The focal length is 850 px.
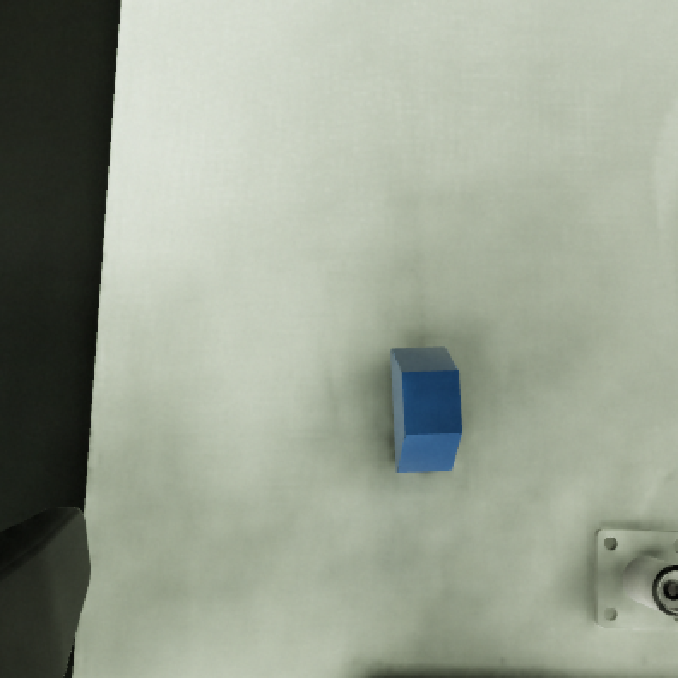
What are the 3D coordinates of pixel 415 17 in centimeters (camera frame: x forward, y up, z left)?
(16.8, 6.2, -1.5)

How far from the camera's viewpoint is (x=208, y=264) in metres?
0.160

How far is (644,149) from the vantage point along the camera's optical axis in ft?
0.541

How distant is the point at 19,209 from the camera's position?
168mm

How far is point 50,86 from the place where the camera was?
0.172 metres

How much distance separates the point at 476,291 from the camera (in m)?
0.160

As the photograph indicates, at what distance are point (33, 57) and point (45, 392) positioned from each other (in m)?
0.067

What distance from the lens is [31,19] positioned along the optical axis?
0.570 feet

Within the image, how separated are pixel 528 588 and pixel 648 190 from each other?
7.8 cm

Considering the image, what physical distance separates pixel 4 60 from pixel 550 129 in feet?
0.357

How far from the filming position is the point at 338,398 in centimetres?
15.7

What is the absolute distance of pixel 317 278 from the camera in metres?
0.160

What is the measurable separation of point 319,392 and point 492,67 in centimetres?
7.2

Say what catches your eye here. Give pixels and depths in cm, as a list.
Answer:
- small blue block (415, 413): 13.0 cm

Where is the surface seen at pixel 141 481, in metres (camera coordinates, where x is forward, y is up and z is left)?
(0.154, -0.026, 0.036)
